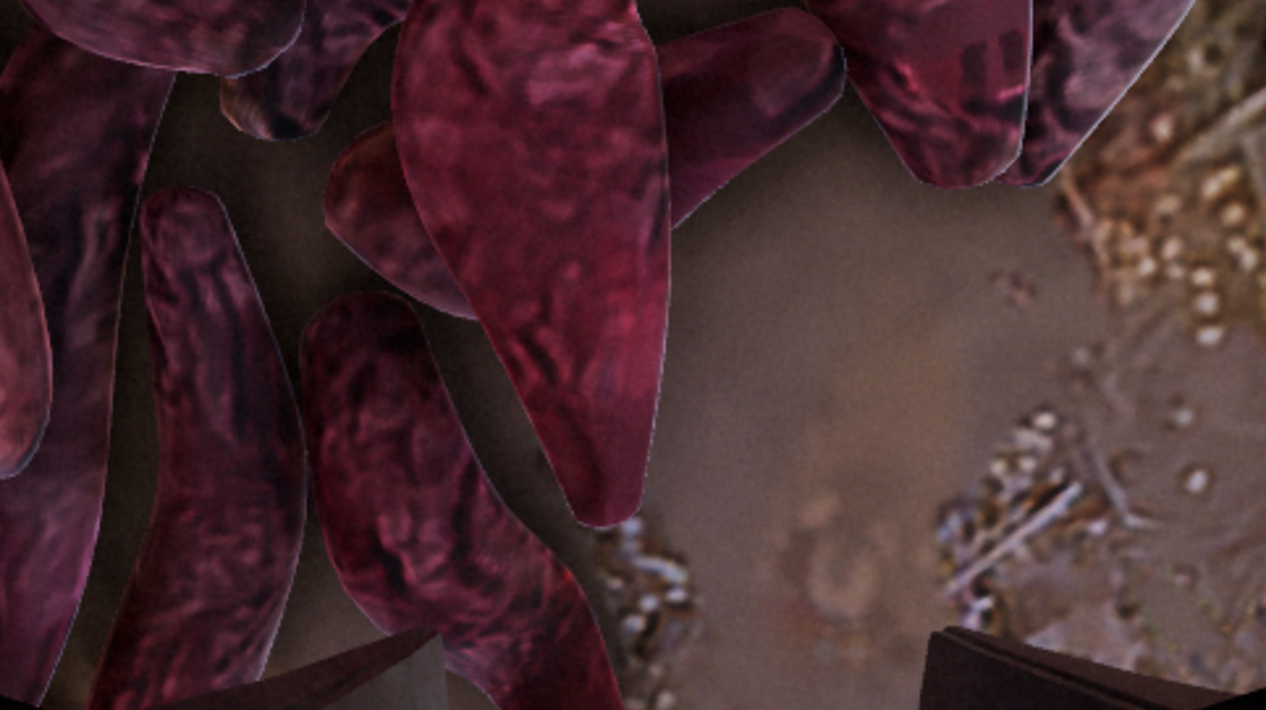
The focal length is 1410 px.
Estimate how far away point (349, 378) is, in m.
0.21
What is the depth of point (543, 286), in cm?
18.4
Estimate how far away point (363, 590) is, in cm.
20.9
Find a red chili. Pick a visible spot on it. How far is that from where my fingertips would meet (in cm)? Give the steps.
Where the fingertips would meet: at (684, 667), depth ≈ 13.0 cm
Red chili: at (564, 158), depth ≈ 18.1 cm
Forward = object depth - fingertip depth = 18.1 - 13.0 = 5.1 cm
Right of the fingertips ≈ -1.3 cm
Down from the fingertips ≈ -4.8 cm
Straight-line distance = √(forward² + right² + down²) = √(5.1² + (-1.3)² + (-4.8)²) = 7.1 cm
